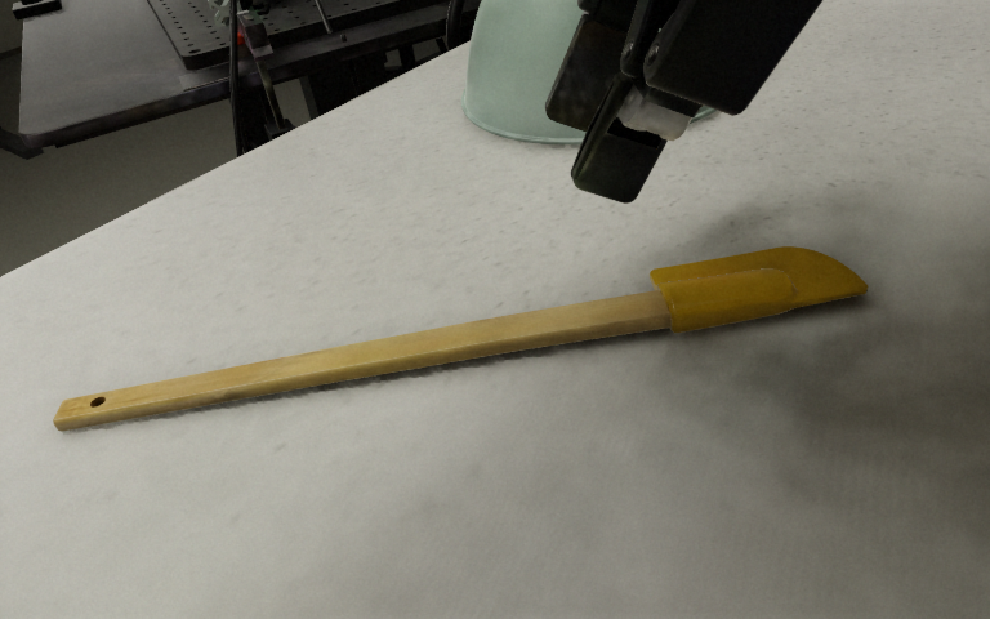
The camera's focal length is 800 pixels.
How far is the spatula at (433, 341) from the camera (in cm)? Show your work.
True span ~ 28.8 cm
Endpoints: (59, 406), (849, 269)
Apparent span = sqrt((849 - 59)**2 + (406 - 269)**2) = 802 px
Distance from the camera = focal length * true span / apparent span = 800 * 28.8 / 802 = 28.7 cm
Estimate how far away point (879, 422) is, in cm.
23.4
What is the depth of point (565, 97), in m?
0.284
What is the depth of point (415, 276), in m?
0.334
